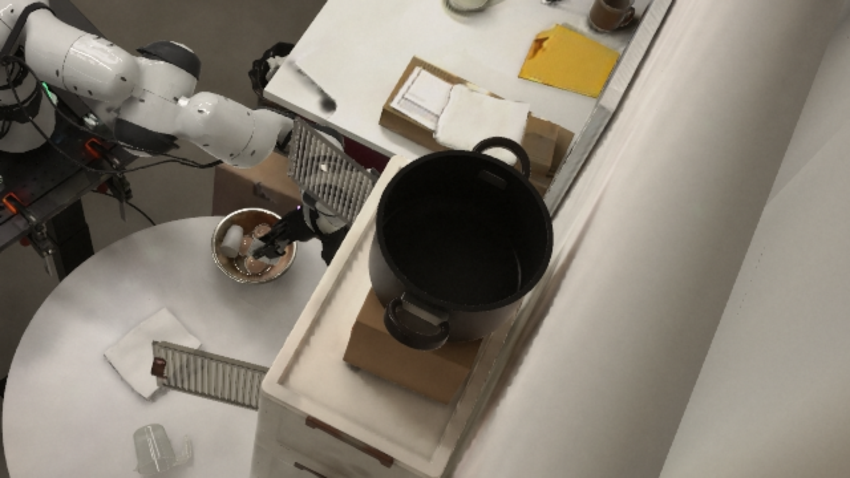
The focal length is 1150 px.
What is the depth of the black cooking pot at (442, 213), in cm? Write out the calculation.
Physical size: about 26.0 cm
Edge pixels: (435, 152), (483, 335)
Size in the image = sqrt((483 - 435)^2 + (335 - 152)^2) = 189 px
Distance from the camera = focal length * physical size / size in the image = 1150 * 26.0 / 189 = 158.2 cm
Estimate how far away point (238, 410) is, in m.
2.52
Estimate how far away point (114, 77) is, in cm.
200.1
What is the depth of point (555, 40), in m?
3.09
